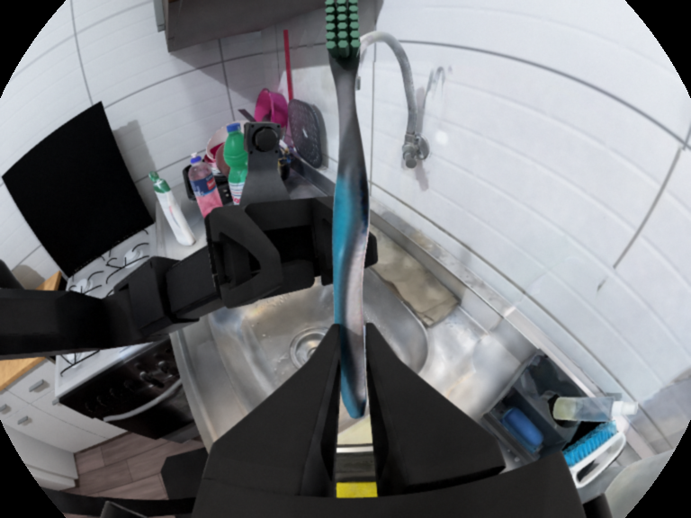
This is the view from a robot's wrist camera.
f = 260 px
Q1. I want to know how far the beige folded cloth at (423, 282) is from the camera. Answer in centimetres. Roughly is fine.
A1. 53

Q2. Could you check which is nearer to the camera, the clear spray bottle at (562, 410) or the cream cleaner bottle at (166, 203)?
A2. clear spray bottle

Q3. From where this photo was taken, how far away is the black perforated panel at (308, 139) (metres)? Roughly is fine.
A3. 0.73

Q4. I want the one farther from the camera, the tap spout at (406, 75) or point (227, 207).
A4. tap spout at (406, 75)

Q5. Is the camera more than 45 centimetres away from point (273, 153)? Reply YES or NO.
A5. NO

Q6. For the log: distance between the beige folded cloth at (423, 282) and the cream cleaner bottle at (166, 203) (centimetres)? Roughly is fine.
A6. 64

